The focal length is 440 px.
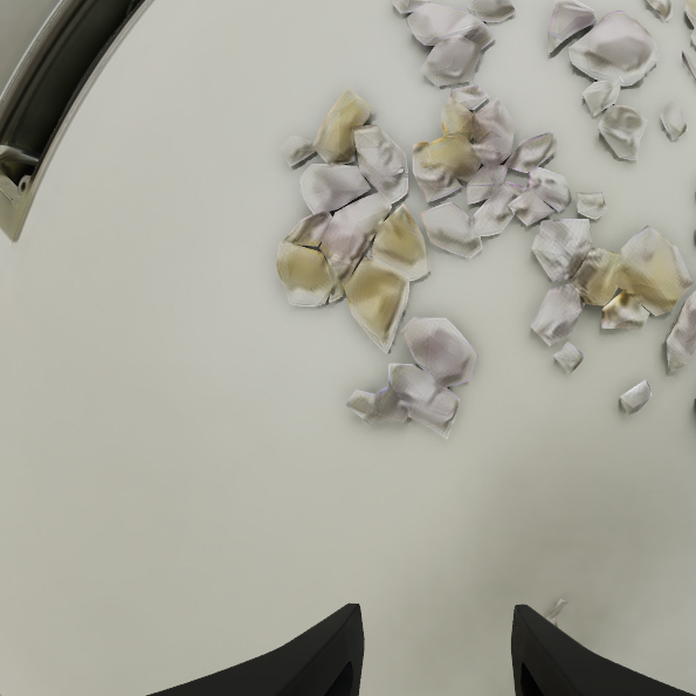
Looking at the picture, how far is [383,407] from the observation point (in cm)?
19.5

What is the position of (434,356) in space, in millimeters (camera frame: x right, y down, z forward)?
(38, 4, 191)

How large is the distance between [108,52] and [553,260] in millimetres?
322

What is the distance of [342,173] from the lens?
0.193 metres

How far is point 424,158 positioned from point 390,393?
10.9 centimetres

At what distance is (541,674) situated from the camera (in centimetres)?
5.4

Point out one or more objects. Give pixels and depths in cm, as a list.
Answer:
- white paper scrap (567, 15): 15.7 cm
- yellow faceted flake (307, 283): 20.3 cm

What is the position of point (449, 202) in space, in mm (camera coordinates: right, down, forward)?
(44, -66, 187)

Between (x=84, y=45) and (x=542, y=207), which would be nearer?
(x=542, y=207)

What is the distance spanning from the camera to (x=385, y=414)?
7.73 inches

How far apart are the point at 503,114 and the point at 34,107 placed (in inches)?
17.19

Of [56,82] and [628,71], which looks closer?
[628,71]

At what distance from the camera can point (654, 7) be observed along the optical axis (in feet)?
0.498

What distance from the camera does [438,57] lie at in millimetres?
179

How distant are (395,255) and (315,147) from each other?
67 millimetres

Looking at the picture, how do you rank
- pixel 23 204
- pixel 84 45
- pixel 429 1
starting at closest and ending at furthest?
pixel 429 1 < pixel 23 204 < pixel 84 45

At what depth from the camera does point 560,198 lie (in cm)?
17.5

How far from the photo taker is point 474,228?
0.185 meters
